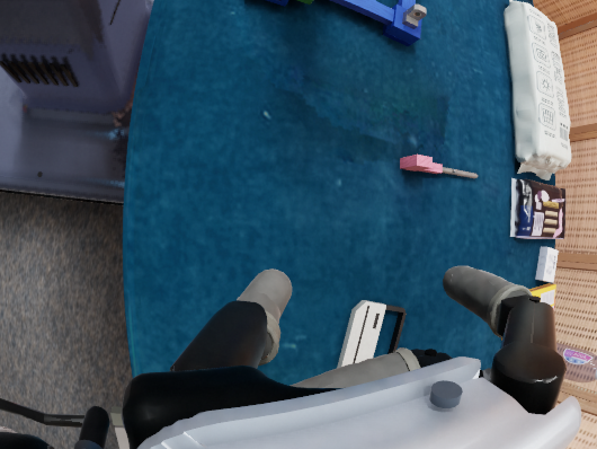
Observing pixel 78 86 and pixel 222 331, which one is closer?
pixel 222 331

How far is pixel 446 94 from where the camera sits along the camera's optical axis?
0.47m

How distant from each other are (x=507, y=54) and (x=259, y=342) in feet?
2.19

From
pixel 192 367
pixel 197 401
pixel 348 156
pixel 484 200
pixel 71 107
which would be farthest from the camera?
pixel 71 107

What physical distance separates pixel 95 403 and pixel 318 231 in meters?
1.05

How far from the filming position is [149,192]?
13.51 inches

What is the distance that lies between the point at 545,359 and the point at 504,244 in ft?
1.72

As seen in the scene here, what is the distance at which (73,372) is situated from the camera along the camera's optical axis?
916 millimetres

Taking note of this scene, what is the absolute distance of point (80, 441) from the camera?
0.08 meters

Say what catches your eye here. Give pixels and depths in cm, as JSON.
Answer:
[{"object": "long white pack", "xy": [534, 100], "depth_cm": 46.5}, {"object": "flat rectangular packet", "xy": [544, 201], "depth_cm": 50.9}, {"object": "white angular panel", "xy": [370, 313], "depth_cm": 41.5}]

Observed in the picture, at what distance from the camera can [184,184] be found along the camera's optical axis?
35.5cm

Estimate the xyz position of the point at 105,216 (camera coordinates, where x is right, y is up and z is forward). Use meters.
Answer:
(-0.581, 0.020, 0.959)

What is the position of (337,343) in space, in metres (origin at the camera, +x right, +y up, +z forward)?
(0.045, -0.145, 0.413)

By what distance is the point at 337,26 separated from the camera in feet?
1.33

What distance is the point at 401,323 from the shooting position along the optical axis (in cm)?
43.0

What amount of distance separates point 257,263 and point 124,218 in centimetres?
14.9

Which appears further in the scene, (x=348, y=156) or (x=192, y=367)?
(x=348, y=156)

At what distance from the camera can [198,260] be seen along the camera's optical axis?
1.184ft
